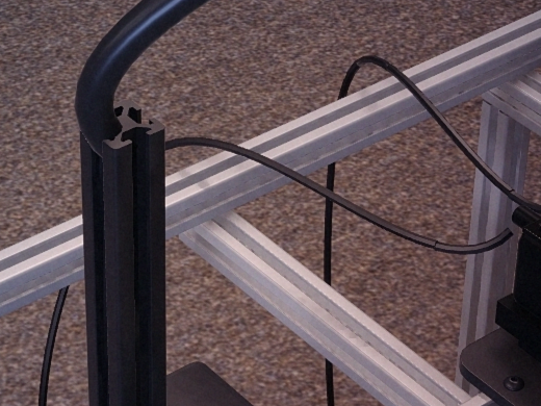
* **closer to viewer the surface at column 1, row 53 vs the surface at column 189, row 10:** the surface at column 189, row 10
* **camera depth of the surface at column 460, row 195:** 1.89 m
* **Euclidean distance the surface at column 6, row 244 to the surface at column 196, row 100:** 0.26 m
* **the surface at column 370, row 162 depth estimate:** 1.93 m
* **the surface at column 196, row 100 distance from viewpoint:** 2.00 m
